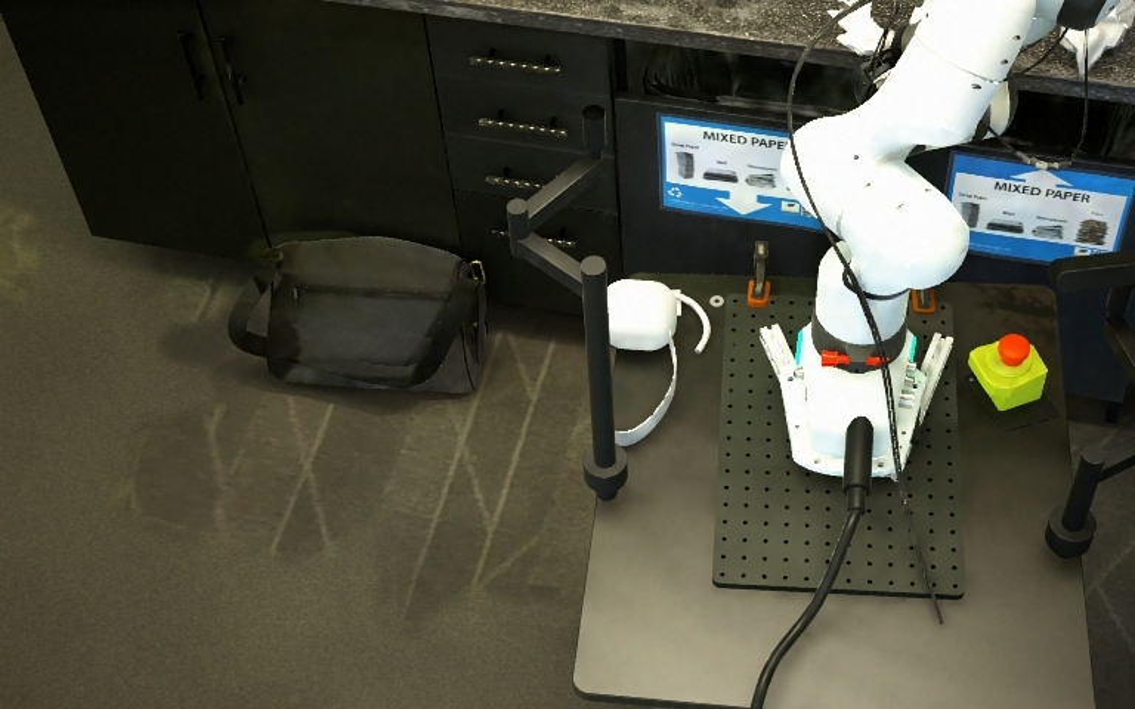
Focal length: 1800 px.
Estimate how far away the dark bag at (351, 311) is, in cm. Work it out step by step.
Physical size ~ 47.0 cm
Edge pixels: (235, 305), (484, 318)
Apparent size = sqrt((484 - 235)**2 + (318 - 305)**2) = 249 px
Distance from the camera = focal length * physical size / apparent size = 1800 * 47.0 / 249 = 339.8 cm
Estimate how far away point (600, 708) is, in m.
3.013
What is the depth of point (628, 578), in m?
2.220
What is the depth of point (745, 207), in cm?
307.0
